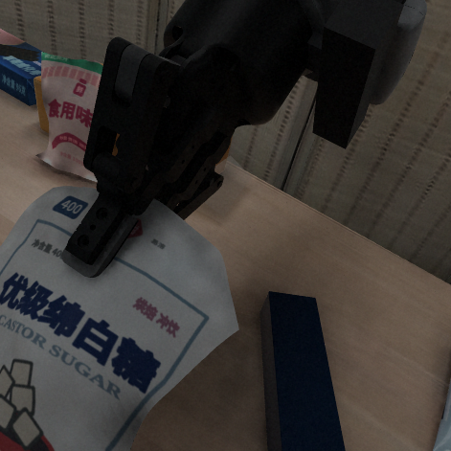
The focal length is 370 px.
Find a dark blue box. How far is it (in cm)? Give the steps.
Location: (287, 376)
Edges: (264, 391), (333, 387)
Size in pixels = √((333 - 264)² + (391 - 387)²) = 69 px
Actual size ≈ 5.9 cm
Depth = focal length · actual size / size in pixels = 370 · 5.9 / 69 = 31.6 cm
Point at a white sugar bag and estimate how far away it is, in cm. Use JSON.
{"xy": [79, 377], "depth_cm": 17.3}
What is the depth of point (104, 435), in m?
0.179
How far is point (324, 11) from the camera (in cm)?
18.9
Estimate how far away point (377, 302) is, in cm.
45.2
